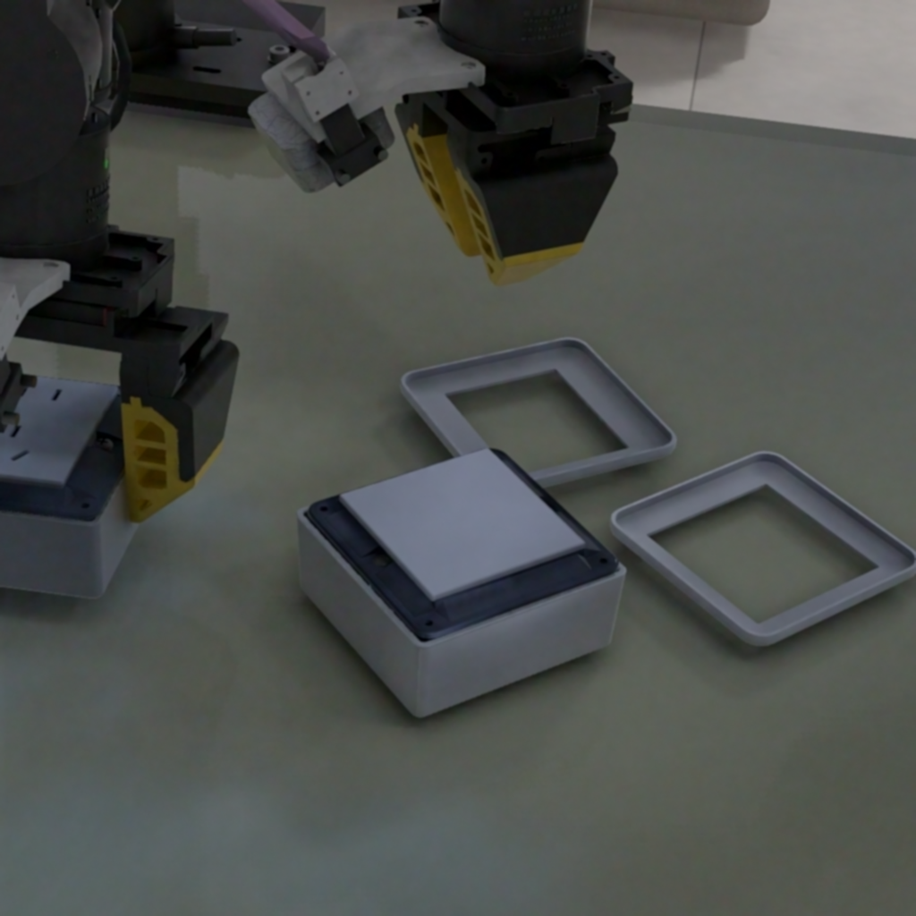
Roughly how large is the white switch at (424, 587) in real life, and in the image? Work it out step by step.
Actual size: about 9.5 cm
Edge pixels: (332, 623), (584, 526)
Size in the image = sqrt((584 - 332)^2 + (623 - 526)^2) = 270 px
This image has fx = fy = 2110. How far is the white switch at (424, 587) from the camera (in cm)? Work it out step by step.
Distance from the camera = focal length * actual size / size in the image = 2110 * 9.5 / 270 = 74.2 cm
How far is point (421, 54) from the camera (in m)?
0.786
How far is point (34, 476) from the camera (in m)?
0.730
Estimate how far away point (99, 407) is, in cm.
76.7
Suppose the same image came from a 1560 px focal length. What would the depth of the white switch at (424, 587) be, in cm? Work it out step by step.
Distance from the camera = focal length * actual size / size in the image = 1560 * 9.5 / 270 = 54.9 cm
